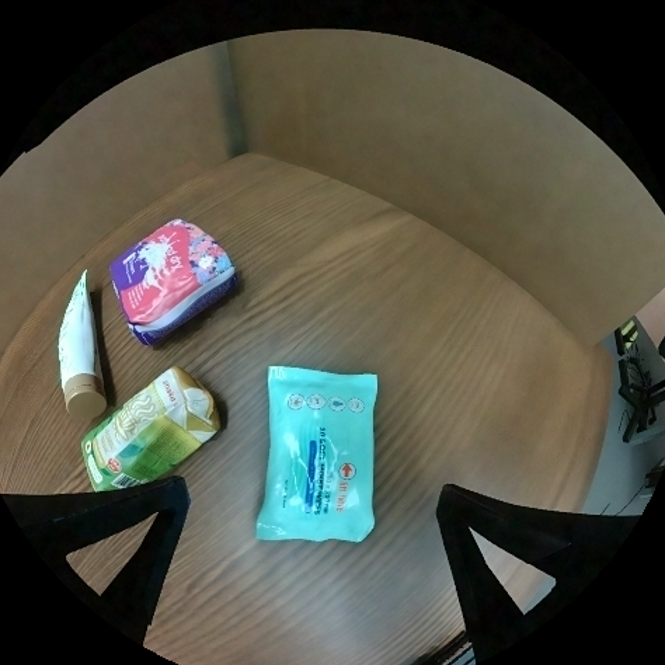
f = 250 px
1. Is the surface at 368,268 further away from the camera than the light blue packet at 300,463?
yes
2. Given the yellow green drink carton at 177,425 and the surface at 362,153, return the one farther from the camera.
Looks like the surface at 362,153.
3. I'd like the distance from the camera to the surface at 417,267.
10.5 inches, roughly.
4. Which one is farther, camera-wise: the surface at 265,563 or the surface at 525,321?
the surface at 525,321
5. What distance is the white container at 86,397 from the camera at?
That's 5.7 inches.
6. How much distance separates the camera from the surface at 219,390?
It's roughly 7.6 inches from the lens.
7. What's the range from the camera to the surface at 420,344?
Maybe 8.6 inches.
